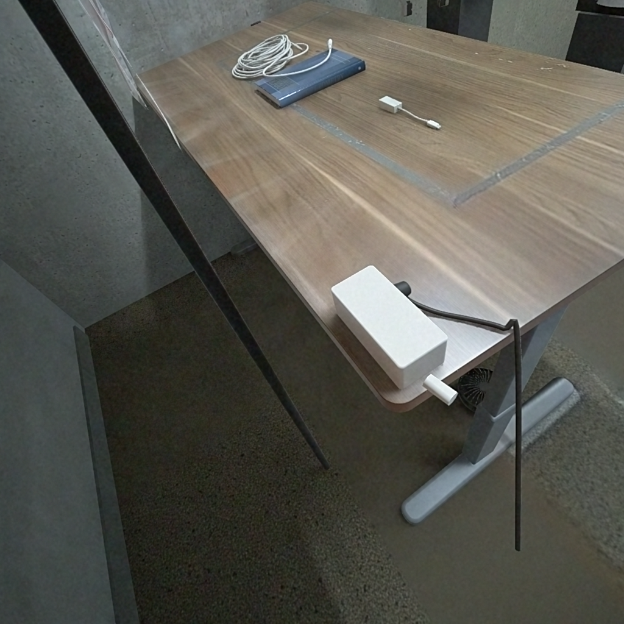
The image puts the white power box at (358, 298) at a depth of 42.8 centimetres.
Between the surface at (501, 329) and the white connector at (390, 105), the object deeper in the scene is the white connector at (390, 105).
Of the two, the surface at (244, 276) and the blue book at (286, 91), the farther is the surface at (244, 276).
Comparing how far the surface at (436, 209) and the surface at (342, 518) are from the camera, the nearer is the surface at (436, 209).
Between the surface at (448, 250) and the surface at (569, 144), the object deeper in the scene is the surface at (569, 144).
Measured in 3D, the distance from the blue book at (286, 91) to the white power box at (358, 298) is 70.1 centimetres.
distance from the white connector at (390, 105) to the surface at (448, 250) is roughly 42.0 centimetres
